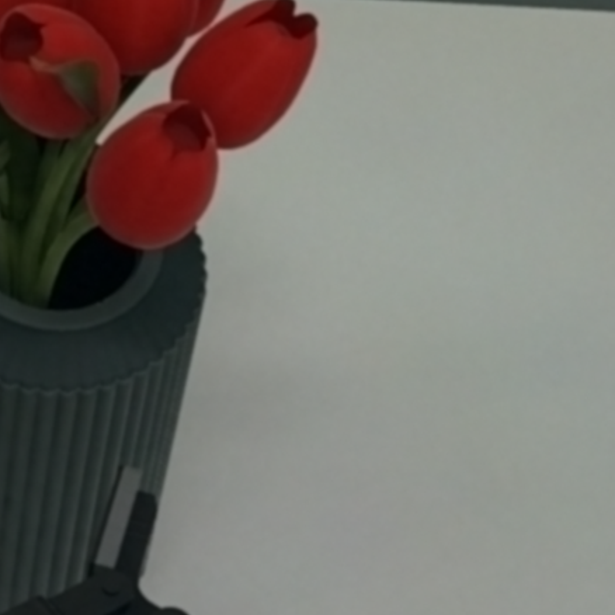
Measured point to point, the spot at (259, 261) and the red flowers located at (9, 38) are 33.3 cm apart.
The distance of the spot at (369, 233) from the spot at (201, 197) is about 37.1 cm.
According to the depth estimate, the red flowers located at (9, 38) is 78.1 cm from the camera.
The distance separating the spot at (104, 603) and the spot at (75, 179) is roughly 14.9 cm.
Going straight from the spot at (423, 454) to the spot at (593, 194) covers 14.5 cm.
